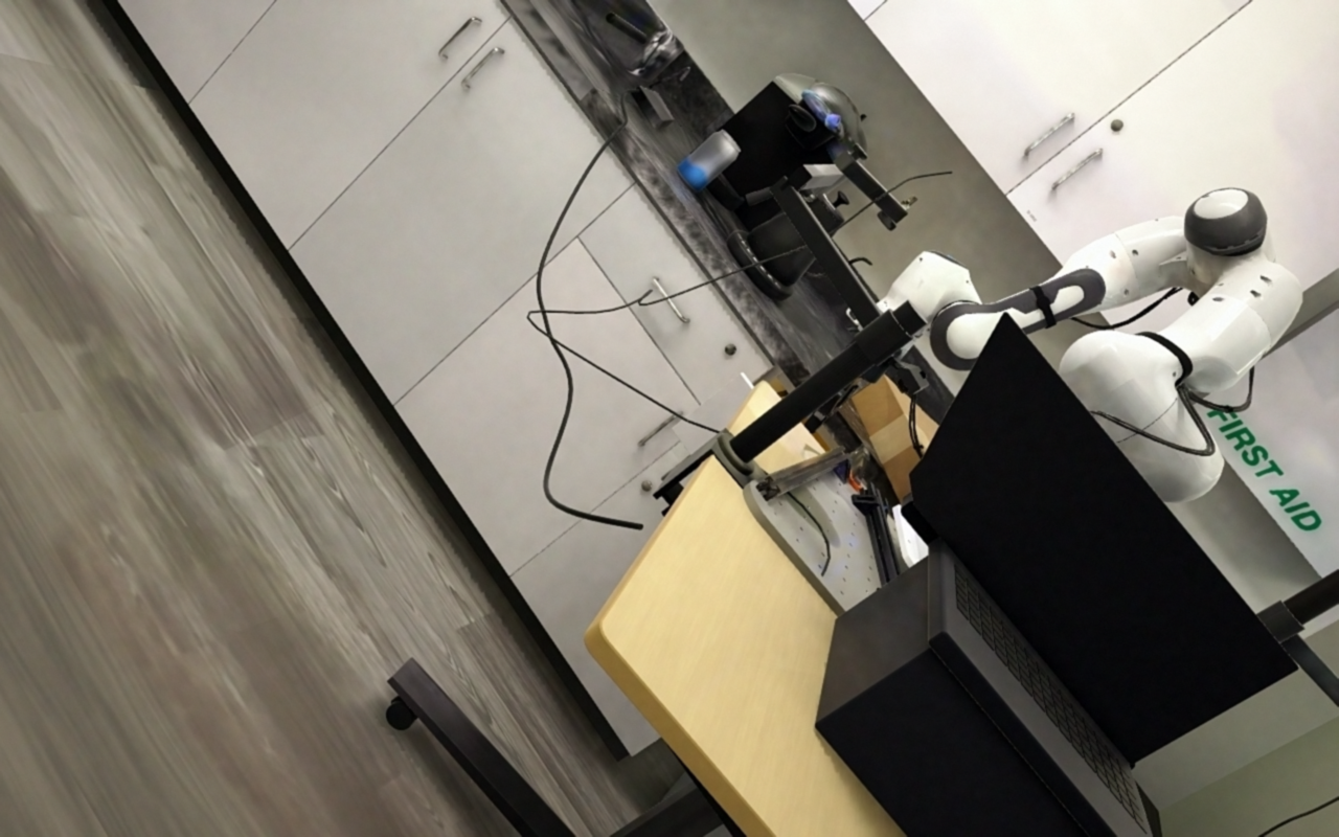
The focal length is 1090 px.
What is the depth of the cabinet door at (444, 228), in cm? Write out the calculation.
True span ≈ 71.9 cm
Opposite edges: (344, 334), (573, 94)
Span in pixels = sqrt((573 - 344)^2 + (334 - 94)^2) = 332 px
Distance from the camera = focal length * true span / span in pixels = 1090 * 71.9 / 332 = 236.1 cm
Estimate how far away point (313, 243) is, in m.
2.36
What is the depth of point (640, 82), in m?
2.48
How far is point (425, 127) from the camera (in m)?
2.23
